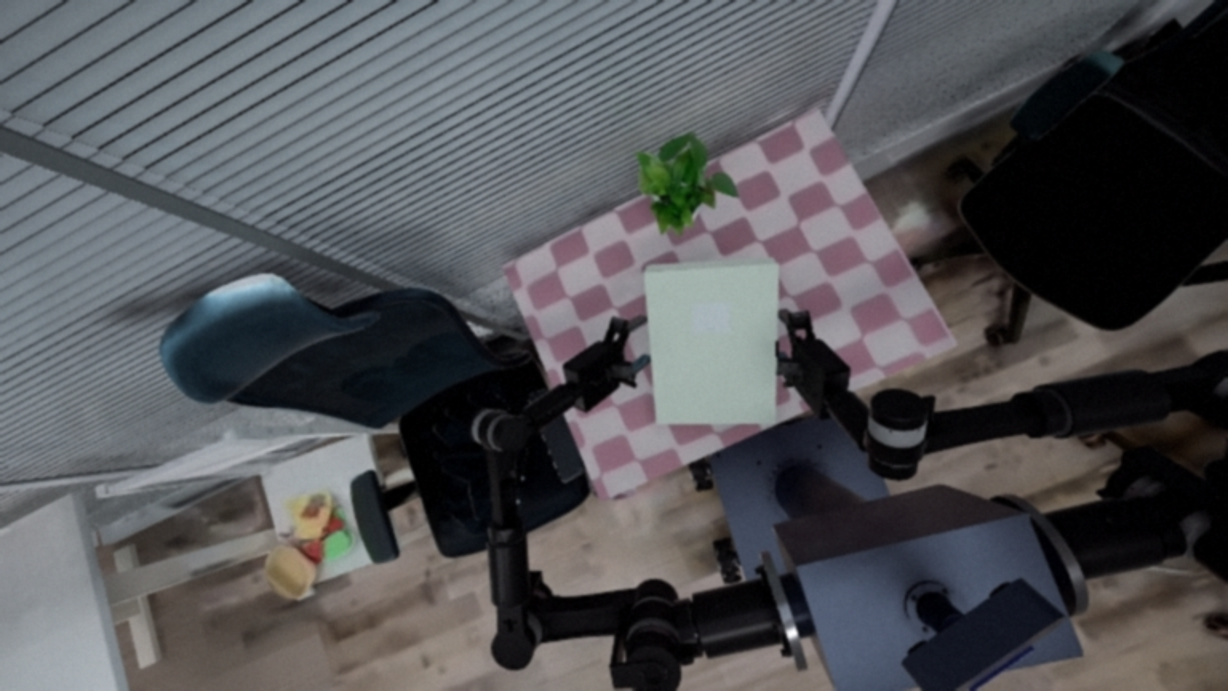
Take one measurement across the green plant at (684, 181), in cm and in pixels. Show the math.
Physical span ≈ 15.7 cm
Endpoints: (666, 142), (698, 211)
Span in the image = √((698 - 666)² + (211 - 142)²) = 76 px
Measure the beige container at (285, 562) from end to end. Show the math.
Physical span ≈ 15.0 cm
Endpoints: (267, 559), (308, 585)
Span in the image = √((308 - 267)² + (585 - 559)²) = 49 px
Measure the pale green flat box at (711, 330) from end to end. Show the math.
Physical span ≈ 33.0 cm
Endpoints: (711, 261), (711, 423)
Span in the image = 423 - 261 = 162 px
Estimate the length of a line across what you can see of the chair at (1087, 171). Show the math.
Physical span ≈ 62.2 cm
Endpoints: (1045, 83), (1153, 310)
Span in the image = √((1153 - 1045)² + (310 - 83)²) = 251 px
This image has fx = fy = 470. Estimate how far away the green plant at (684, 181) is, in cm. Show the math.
Distance = focal length · physical span / span in the image = 470 · 15.7 / 76 = 97.1 cm
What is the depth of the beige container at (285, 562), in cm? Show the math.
Distance = focal length · physical span / span in the image = 470 · 15.0 / 49 = 143.9 cm
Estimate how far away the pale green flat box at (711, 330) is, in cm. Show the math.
Distance = focal length · physical span / span in the image = 470 · 33.0 / 162 = 95.7 cm
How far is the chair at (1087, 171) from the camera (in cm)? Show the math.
Distance = focal length · physical span / span in the image = 470 · 62.2 / 251 = 116.5 cm
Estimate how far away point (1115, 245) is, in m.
1.202
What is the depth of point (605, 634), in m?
0.834
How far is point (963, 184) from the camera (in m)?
1.715
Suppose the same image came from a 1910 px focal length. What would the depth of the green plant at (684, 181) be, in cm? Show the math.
Distance = focal length · physical span / span in the image = 1910 · 15.7 / 76 = 394.6 cm
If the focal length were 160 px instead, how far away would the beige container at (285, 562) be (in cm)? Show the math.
Distance = focal length · physical span / span in the image = 160 · 15.0 / 49 = 49.0 cm
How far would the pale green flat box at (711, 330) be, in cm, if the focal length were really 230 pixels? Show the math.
Distance = focal length · physical span / span in the image = 230 · 33.0 / 162 = 46.9 cm
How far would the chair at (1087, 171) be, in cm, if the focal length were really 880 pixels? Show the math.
Distance = focal length · physical span / span in the image = 880 · 62.2 / 251 = 218.1 cm
